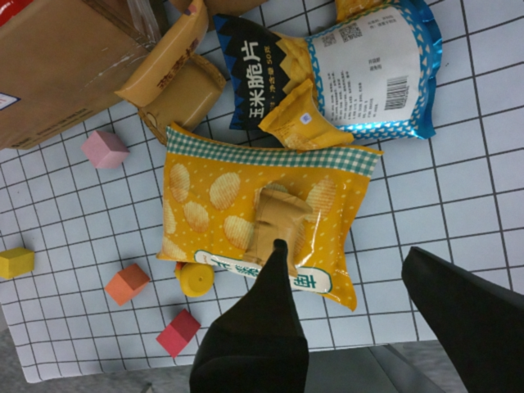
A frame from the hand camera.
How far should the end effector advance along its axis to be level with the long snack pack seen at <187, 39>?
18.0 cm

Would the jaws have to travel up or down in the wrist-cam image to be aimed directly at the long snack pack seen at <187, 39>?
Up

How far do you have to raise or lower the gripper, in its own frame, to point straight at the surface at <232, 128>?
Up by 4.6 cm

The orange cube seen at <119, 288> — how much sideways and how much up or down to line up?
Left by 23.8 cm, down by 16.0 cm

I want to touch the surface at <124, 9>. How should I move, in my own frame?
Left by 16.6 cm, up by 15.2 cm, forward by 15.1 cm

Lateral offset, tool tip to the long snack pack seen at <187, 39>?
Left by 12.1 cm

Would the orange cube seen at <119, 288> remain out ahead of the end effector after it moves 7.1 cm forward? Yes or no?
Yes

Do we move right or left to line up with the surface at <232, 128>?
Left

